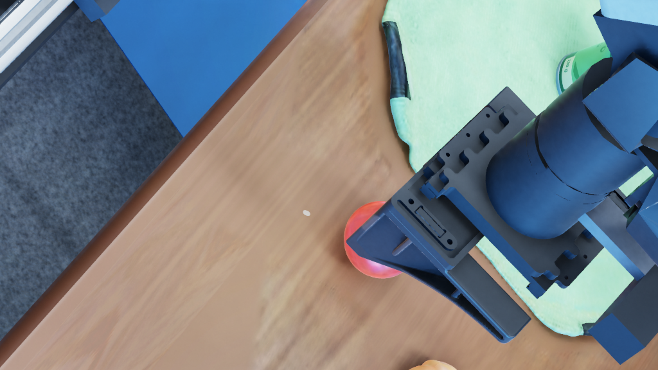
So how far away from us is pixel <619, 141> in this picture? Round it.
1.2 meters
What's the z-distance of pixel <634, 83> from the camera? Round it.
1.2 meters
camera to pixel <633, 63> longer than camera to pixel <71, 67>? (yes/no)
no
So how far away from us is pixel <466, 277> in this picture? Round it.
1.3 meters
Is it more than 1.5 meters from the camera to pixel <63, 259>? (yes/no)
yes
What is the distance between the camera and pixel <556, 289>? Round it.
1.5 meters
